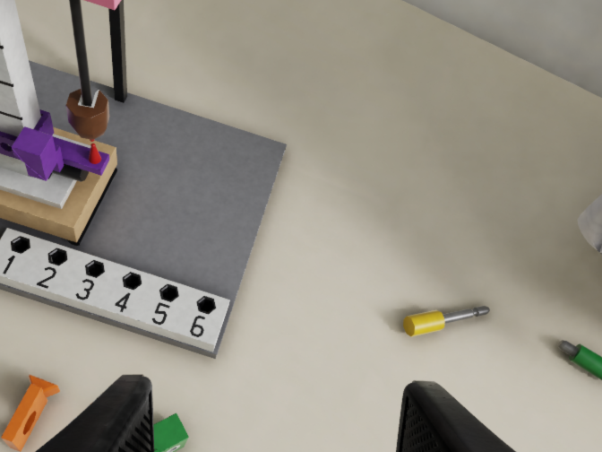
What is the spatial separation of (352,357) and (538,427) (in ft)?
0.455

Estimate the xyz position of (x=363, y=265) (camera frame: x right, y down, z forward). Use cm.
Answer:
(4.7, 3.1, 48.2)

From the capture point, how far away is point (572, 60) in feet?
2.060

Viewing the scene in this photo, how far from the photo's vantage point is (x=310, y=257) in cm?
47.6

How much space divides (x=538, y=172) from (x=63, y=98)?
41.3 cm

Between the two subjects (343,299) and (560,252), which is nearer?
(343,299)

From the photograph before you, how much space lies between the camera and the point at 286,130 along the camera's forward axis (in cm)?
53.5

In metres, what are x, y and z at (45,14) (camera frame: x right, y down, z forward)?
(-0.227, -0.187, 0.546)

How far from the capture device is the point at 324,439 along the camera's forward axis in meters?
0.407

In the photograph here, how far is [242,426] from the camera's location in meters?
0.400

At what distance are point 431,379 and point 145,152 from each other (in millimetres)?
272

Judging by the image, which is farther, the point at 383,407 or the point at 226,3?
the point at 226,3

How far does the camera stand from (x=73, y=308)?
40.5 cm

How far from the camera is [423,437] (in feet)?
0.351

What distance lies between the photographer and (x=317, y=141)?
536 millimetres

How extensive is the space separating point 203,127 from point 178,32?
12.0cm

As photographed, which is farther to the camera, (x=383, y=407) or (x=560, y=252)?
(x=560, y=252)
